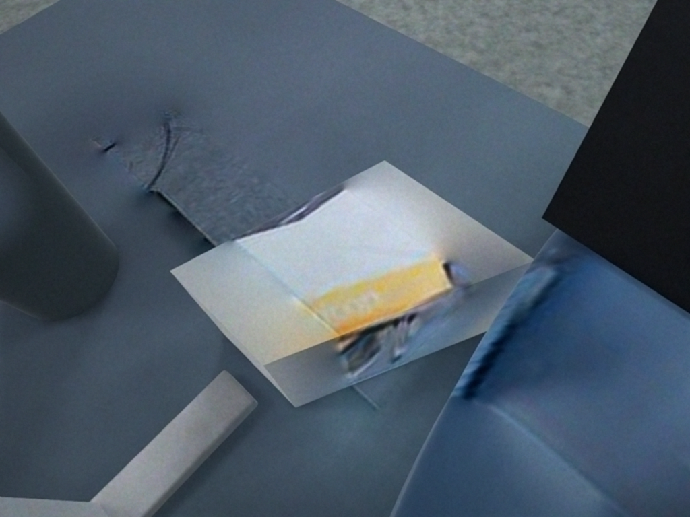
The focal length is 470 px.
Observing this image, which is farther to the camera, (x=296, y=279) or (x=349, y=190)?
(x=349, y=190)

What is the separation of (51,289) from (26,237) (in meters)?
0.118

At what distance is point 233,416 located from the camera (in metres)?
0.670

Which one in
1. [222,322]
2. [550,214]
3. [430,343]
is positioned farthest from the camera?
[430,343]

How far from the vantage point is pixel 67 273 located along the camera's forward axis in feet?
2.348

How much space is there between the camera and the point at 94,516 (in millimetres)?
587

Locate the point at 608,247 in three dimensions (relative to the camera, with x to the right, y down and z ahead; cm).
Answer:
(17.9, -0.8, 32.2)

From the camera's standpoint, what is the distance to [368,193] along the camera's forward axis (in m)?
0.607

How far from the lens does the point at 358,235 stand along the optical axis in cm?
57.7

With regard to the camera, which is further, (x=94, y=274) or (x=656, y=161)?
(x=94, y=274)

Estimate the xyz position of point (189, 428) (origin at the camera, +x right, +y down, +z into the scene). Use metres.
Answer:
(-0.219, 0.240, 0.666)

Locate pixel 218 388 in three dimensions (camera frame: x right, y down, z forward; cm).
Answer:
(-18.5, 19.0, 69.1)

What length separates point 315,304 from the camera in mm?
537

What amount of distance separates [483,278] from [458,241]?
5.5 centimetres

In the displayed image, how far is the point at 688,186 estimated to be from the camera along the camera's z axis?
0.820 ft

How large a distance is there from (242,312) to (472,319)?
0.314m

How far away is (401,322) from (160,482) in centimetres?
39.5

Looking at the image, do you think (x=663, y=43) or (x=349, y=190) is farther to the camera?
(x=349, y=190)

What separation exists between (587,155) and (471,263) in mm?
274

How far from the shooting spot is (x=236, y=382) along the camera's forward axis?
694mm

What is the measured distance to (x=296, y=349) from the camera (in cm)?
51.3

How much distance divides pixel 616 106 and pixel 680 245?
0.095 meters

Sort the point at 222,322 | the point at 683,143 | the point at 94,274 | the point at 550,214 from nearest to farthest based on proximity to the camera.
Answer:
the point at 683,143 → the point at 550,214 → the point at 222,322 → the point at 94,274
